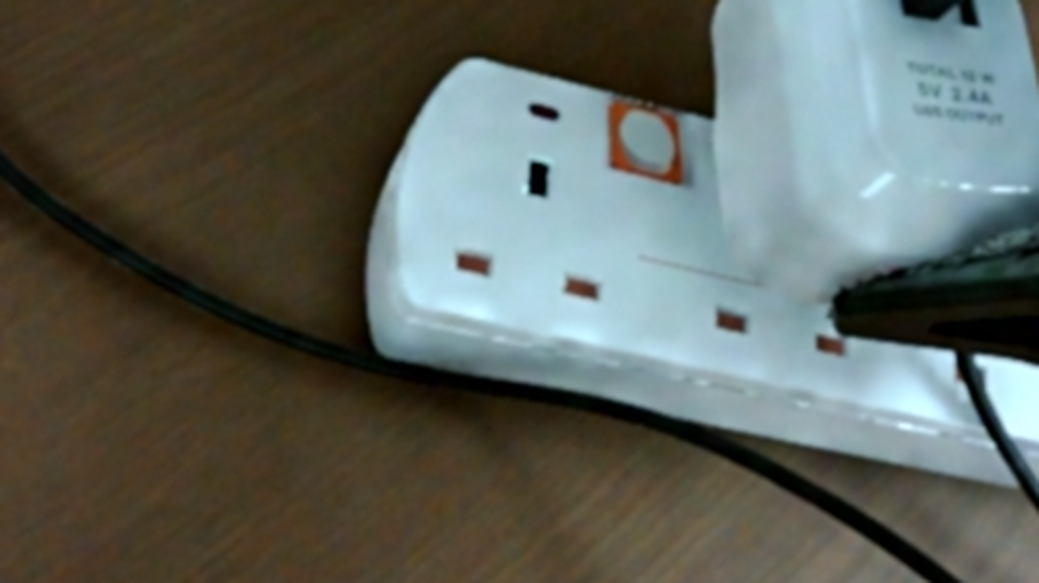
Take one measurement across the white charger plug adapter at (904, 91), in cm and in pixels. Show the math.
True size ≈ 5.3 cm
Endpoints: (714, 133), (1033, 64)
Apparent size = √((1033 − 714)² + (133 − 64)²) = 326 px
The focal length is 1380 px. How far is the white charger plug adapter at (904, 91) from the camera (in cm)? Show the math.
Distance = focal length × true size ÷ apparent size = 1380 × 5.3 ÷ 326 = 22.4 cm
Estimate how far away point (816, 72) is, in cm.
21.8
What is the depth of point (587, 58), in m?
0.33
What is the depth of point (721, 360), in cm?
27.4
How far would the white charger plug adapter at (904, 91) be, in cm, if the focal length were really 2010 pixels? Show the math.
Distance = focal length × true size ÷ apparent size = 2010 × 5.3 ÷ 326 = 32.7 cm
